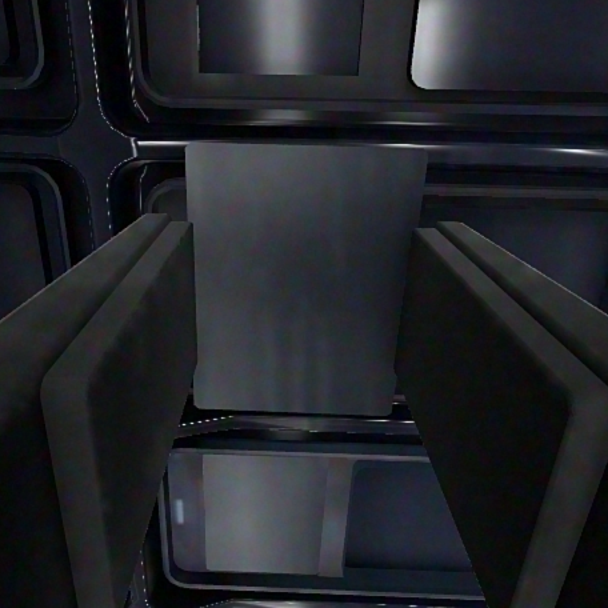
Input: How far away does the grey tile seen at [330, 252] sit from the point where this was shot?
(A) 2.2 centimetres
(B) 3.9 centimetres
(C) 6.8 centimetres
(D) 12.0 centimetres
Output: (C)
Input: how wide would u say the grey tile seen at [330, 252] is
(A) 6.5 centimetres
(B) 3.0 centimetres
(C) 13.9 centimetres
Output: (B)
